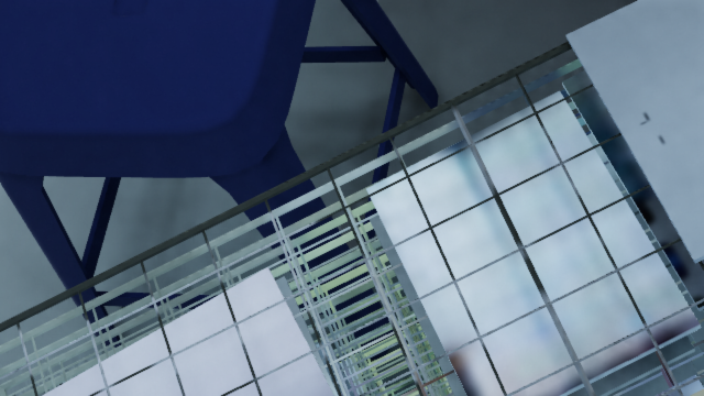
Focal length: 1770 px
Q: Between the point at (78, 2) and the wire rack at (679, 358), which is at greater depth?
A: point at (78, 2)
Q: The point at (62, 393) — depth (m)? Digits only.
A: 1.42
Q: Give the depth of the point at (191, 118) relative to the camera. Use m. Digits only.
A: 1.66
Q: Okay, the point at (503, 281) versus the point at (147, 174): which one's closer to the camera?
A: point at (503, 281)
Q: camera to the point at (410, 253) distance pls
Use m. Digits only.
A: 1.39
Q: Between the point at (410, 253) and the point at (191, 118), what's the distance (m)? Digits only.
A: 0.35
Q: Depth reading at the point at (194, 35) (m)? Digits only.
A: 1.71
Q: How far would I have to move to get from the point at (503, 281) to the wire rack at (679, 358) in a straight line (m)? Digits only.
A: 0.14
